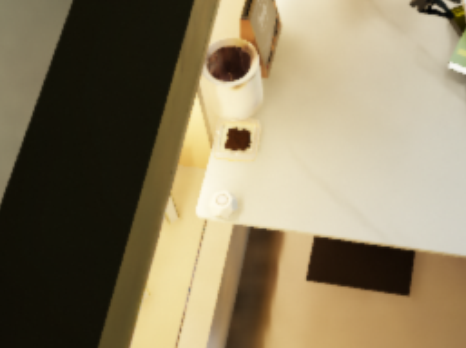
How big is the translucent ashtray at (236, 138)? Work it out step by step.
True size ~ 10.3 cm
Opposite edges: (215, 135), (258, 142)
Size in pixels = sqrt((258 - 215)**2 + (142 - 135)**2) = 44 px
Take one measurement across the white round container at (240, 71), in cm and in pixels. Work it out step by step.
True size ~ 18.4 cm
Opposite edges: (232, 38), (232, 117)
Size in pixels = 117 - 38 = 79 px
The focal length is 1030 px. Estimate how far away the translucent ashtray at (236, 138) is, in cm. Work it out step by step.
Distance from the camera = focal length * true size / size in pixels = 1030 * 10.3 / 44 = 241.1 cm
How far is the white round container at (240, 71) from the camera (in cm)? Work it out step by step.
Distance from the camera = focal length * true size / size in pixels = 1030 * 18.4 / 79 = 239.9 cm
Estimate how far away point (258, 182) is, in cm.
231.7
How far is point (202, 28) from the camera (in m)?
2.160
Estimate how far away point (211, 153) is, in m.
2.361
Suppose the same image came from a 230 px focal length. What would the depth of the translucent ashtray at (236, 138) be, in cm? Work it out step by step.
Distance from the camera = focal length * true size / size in pixels = 230 * 10.3 / 44 = 53.8 cm
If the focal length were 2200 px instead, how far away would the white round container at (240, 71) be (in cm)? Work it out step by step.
Distance from the camera = focal length * true size / size in pixels = 2200 * 18.4 / 79 = 512.4 cm
